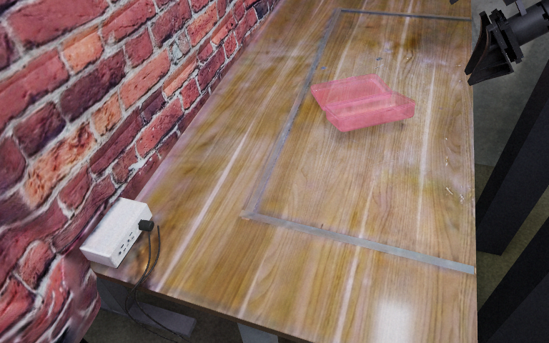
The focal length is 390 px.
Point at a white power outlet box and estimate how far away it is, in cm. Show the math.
Position in the image: (112, 229)
Edges: (95, 262), (137, 201)
Size in the image = sqrt((137 - 95)^2 + (262 - 201)^2) = 74 px
Real size: about 14.5 cm
Distance = focal length * real size / size in the image = 390 * 14.5 / 74 = 76.4 cm
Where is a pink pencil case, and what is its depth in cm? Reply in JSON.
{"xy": [337, 98], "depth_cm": 112.2}
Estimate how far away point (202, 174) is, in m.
0.946
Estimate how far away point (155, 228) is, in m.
0.843
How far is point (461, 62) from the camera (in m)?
1.220
